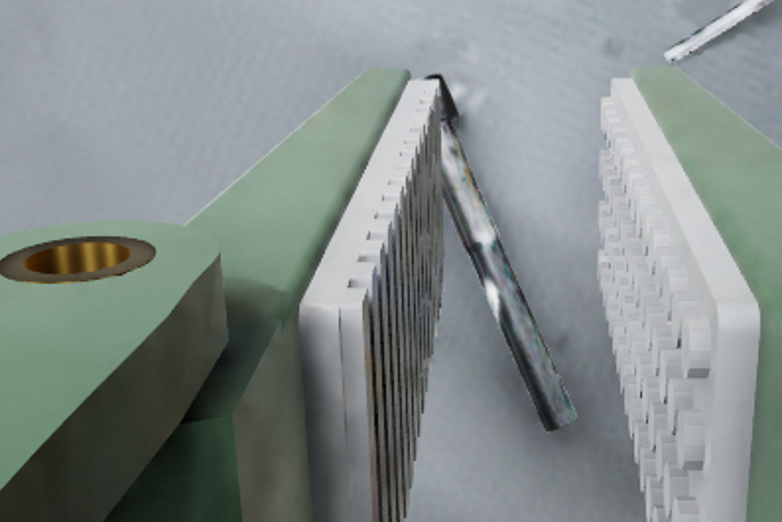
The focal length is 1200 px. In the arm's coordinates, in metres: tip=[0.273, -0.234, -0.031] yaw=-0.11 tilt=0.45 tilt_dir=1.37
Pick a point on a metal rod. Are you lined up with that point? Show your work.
Metal rod: at (526, 331)
Where the gripper would land: (506, 247)
Error right in the image ≈ 0.002 m
Error up in the image ≈ -0.012 m
Image right, in the arm's axes = (cos(yaw), sin(yaw)) = (cos(-0.11), sin(-0.11)) = (0.994, -0.110)
Image up, in the arm's axes = (-sin(yaw), cos(yaw)) = (0.110, 0.994)
Move = error right × image right + error up × image up = 0.002 × (0.994, -0.110) + (-0.012) × (0.110, 0.994) = (0.001, -0.012) m
Goal = tip + move = (0.273, -0.234) + (0.001, -0.012) = (0.274, -0.246) m
Distance to move = √(0.001² + (-0.012)²) = 0.012 m
Lined up (within 0.02 m)? 0.012 < 0.02, so yes
